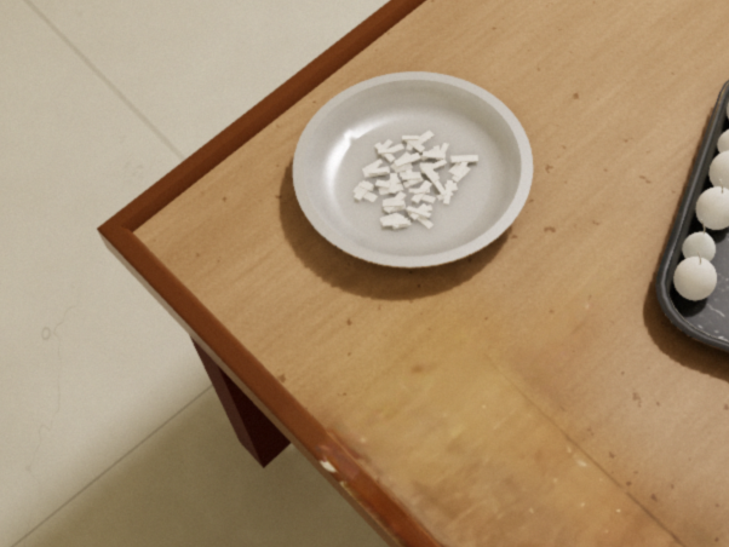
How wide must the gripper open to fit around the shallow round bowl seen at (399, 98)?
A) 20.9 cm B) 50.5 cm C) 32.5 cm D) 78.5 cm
A
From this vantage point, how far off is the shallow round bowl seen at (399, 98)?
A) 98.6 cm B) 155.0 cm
A
